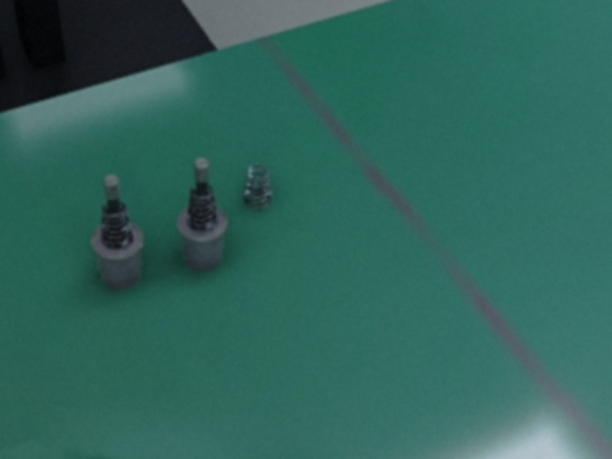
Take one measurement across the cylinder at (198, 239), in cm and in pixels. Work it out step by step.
True span ≈ 2.6 cm
Edges: (180, 239), (224, 239)
Apparent span = 224 - 180 = 44 px
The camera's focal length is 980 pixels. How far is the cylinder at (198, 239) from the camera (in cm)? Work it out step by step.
Distance from the camera = focal length × true span / apparent span = 980 × 2.6 / 44 = 57.9 cm
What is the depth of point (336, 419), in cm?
53.1
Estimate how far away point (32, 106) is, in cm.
70.4
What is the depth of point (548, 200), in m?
0.652
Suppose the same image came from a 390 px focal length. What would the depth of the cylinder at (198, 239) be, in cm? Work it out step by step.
Distance from the camera = focal length × true span / apparent span = 390 × 2.6 / 44 = 23.0 cm
